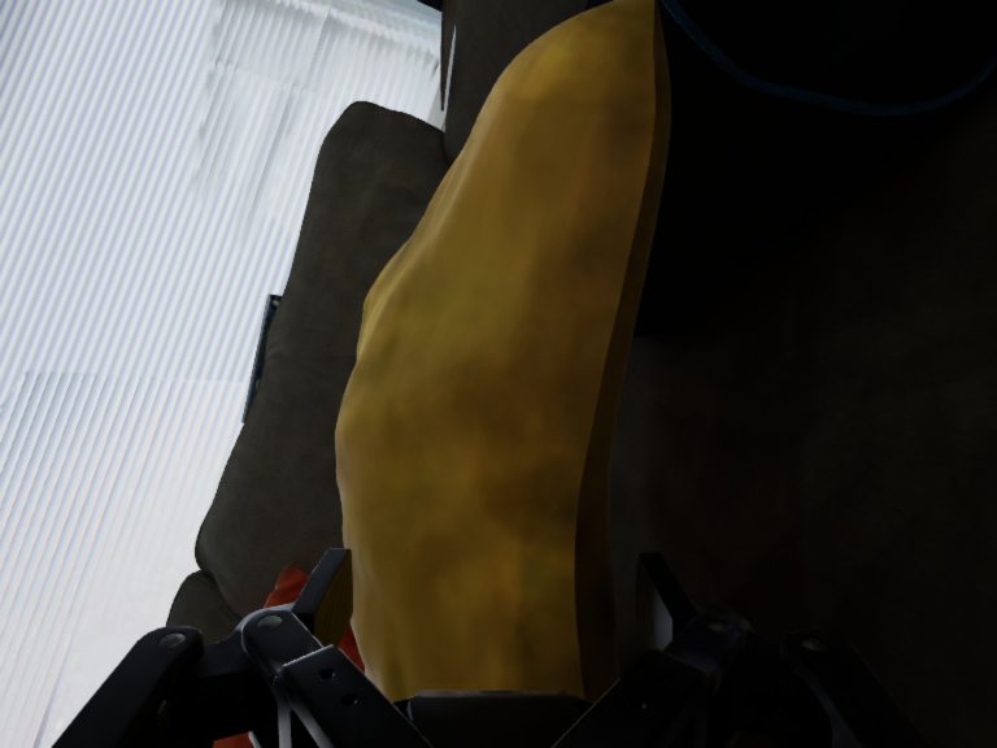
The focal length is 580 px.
I'm aiming for the yellow pillow near (458, 427): left or right from here? Answer: Left
How far is the yellow pillow near (458, 427) from the tool's pointing line, up or down, in the wrist camera image, in centimetres? No need to be exact. Answer: Up 4 centimetres
Where do I need to move, side to side and up and down, to be pointing at the spot at (817, 596), in centimetres? No need to be exact. Answer: Right 12 centimetres / down 3 centimetres
Please report the distance between the fingertips and the spot at (745, 3). Measure in centimetres. No need to be exact. Answer: 20 centimetres
The spot at (740, 468), relative to the gripper: left side or right side? Answer: Right
